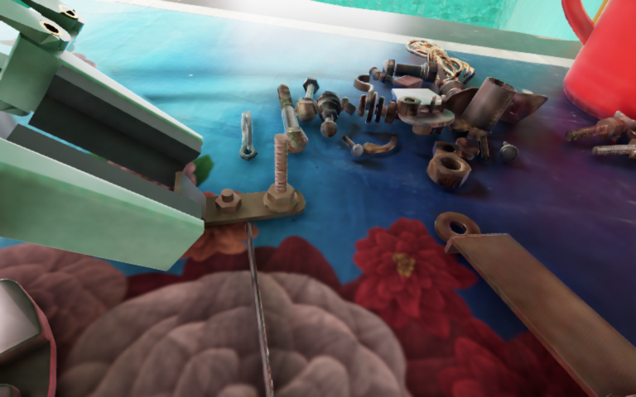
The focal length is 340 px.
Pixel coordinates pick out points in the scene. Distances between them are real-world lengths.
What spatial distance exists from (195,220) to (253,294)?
0.030 meters

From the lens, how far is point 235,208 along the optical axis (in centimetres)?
13.2

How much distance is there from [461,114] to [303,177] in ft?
0.396

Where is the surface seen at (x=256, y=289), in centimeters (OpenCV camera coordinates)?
(-2.0, 2.9, 11.0)

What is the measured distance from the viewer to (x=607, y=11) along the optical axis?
0.739 ft

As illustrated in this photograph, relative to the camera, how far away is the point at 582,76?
0.238 m

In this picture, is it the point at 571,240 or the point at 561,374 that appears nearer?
the point at 561,374

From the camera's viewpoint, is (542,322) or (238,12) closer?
(542,322)

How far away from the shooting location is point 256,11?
1.206 feet

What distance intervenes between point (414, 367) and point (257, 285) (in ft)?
0.174

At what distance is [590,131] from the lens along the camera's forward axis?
20.1 cm

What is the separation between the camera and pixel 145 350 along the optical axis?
0.095m

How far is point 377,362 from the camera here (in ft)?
0.322

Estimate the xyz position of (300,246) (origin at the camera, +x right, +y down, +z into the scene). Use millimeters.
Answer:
(-7, 18, 128)

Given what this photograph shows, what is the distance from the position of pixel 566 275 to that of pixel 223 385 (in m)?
0.127

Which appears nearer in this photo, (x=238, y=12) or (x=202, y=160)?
(x=202, y=160)

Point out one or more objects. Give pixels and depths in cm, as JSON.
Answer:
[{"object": "split pin", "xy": [248, 130], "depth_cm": 18.0}, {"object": "bolt", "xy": [329, 98], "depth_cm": 19.1}, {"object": "reddish-brown block", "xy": [402, 84], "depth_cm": 23.3}, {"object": "thin metal rod", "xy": [269, 385], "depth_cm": 8.9}, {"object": "flat rusty strap", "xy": [556, 303], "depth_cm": 10.0}]

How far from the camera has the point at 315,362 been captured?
0.317 ft
